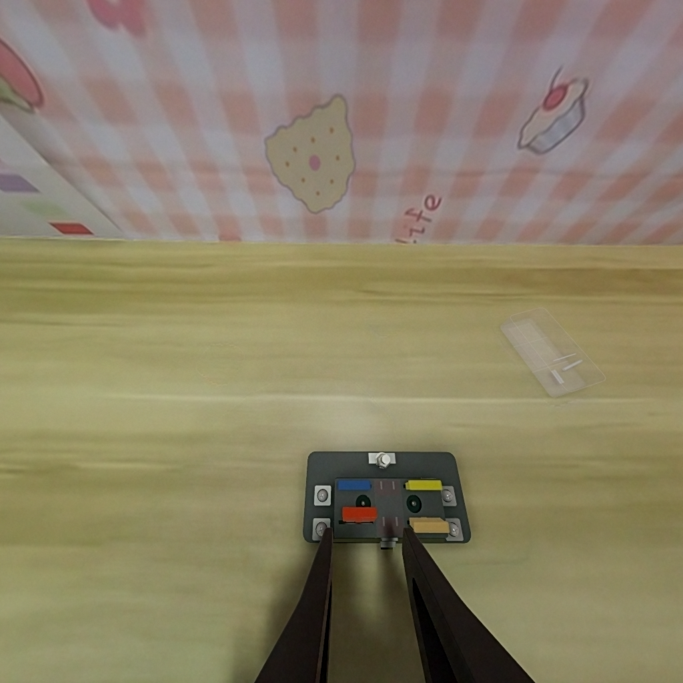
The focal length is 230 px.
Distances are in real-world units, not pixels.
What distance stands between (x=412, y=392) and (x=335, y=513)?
98 mm

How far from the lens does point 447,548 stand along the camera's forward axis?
138mm

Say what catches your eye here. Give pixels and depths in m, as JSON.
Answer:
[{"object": "clear plastic box", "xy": [561, 352], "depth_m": 0.201}, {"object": "amber fuse", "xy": [421, 527], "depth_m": 0.118}, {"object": "red fuse", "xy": [365, 514], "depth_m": 0.121}]

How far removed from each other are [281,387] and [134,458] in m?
0.11

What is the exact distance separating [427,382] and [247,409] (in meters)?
0.14

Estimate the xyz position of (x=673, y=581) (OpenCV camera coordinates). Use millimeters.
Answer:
(188, 136, 132)

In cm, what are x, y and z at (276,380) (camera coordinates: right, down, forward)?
(-5.2, 3.1, 18.8)

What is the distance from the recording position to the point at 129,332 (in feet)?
0.69

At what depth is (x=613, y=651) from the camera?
119 mm

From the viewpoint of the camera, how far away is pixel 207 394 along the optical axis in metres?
0.18

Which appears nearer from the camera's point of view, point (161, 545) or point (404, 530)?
point (404, 530)

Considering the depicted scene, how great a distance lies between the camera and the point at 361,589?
5.10 inches

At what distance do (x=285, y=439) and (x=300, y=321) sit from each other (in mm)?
101

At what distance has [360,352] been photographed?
0.20 meters

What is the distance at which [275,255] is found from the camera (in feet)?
0.85

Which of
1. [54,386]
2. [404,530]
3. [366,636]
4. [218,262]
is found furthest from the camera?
[218,262]

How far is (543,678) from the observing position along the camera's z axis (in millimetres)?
115

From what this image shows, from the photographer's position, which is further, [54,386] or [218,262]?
[218,262]
